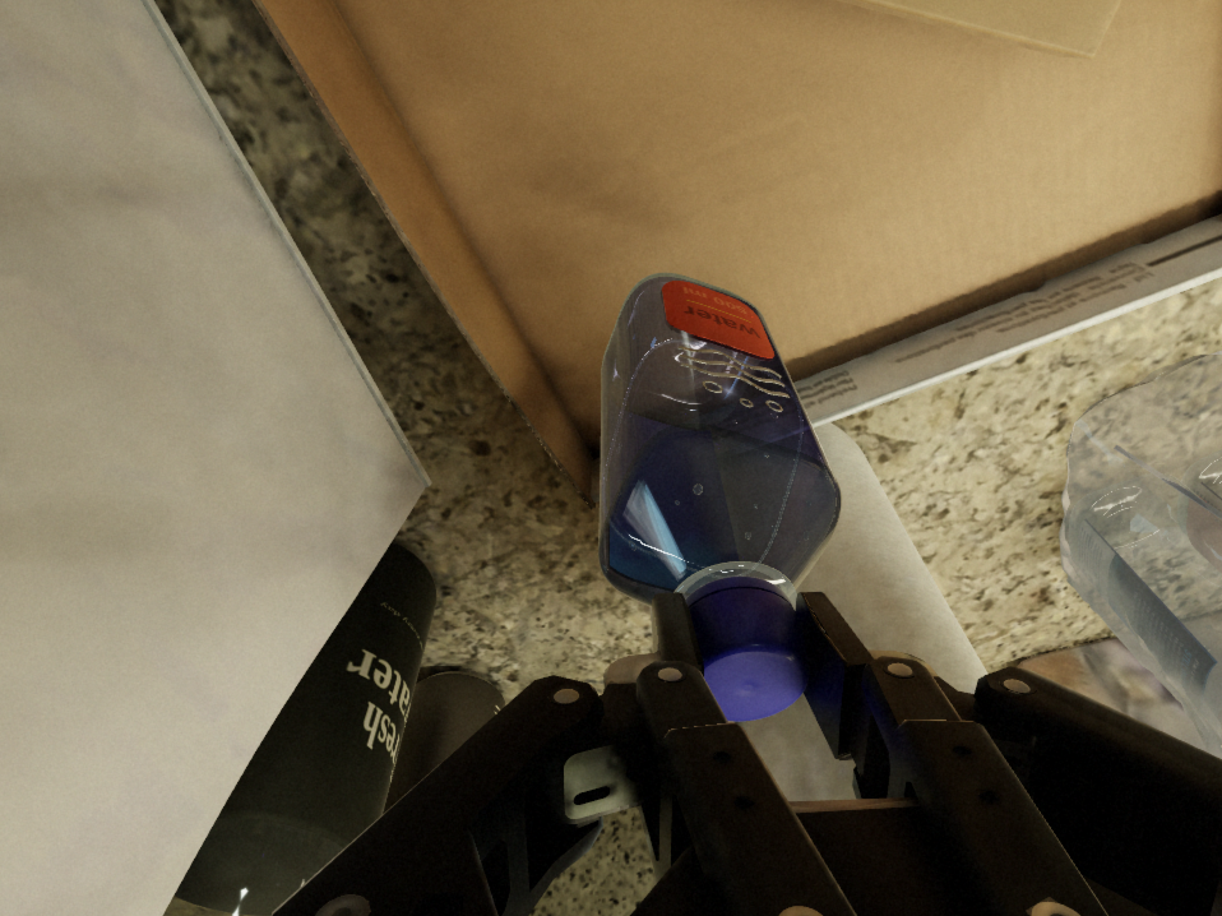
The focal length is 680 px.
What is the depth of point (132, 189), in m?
0.177
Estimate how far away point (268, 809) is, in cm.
25.1
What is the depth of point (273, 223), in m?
0.232
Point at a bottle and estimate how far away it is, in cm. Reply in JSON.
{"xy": [711, 502], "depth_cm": 17.1}
